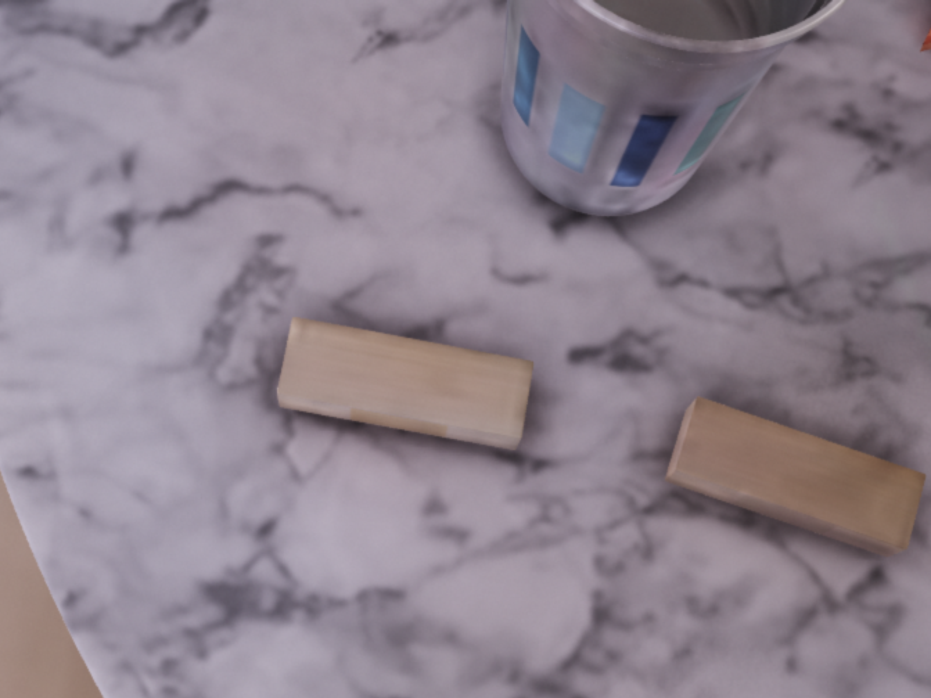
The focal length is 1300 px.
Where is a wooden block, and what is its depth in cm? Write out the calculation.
Position in the image: (772, 485)
Opposite edges: (677, 437), (915, 518)
Size in pixels = √((915 − 677)² + (518 − 437)²) = 251 px
Physical size ≈ 7.7 cm
Depth = focal length × physical size ÷ size in pixels = 1300 × 7.7 ÷ 251 = 39.9 cm
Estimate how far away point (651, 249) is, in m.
0.428
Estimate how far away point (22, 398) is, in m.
0.402
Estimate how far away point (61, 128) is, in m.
0.420
